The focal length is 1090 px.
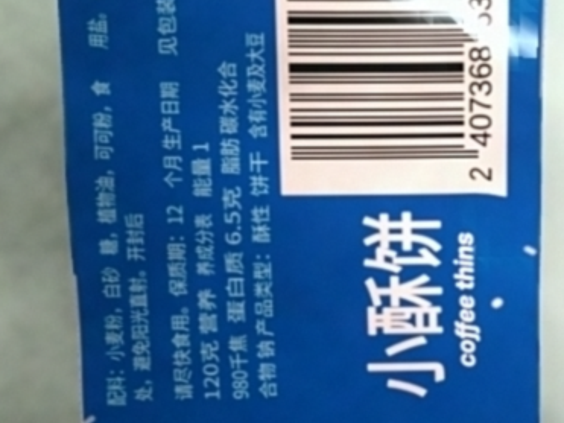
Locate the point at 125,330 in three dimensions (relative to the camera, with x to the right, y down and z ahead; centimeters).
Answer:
(-1.8, 1.3, 12.5)

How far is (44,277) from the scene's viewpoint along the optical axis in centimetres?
18.6

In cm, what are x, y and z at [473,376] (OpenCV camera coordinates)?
(2.2, 1.9, 12.5)

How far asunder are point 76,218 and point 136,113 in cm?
1.3

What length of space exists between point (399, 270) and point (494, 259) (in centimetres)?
1.1

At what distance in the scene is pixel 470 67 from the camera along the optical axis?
12.1 centimetres

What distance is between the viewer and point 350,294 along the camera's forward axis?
0.409 ft

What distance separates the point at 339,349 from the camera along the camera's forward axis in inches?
4.94

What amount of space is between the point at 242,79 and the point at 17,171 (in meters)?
0.075

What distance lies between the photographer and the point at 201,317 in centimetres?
12.5

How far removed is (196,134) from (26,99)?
6.9 centimetres

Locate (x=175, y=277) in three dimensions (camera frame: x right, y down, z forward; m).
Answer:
(-0.012, 0.007, 0.124)

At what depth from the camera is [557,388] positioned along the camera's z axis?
0.182 metres

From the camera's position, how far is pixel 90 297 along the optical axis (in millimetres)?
124

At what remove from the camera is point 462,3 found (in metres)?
0.120

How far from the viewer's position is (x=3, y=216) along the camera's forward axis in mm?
186
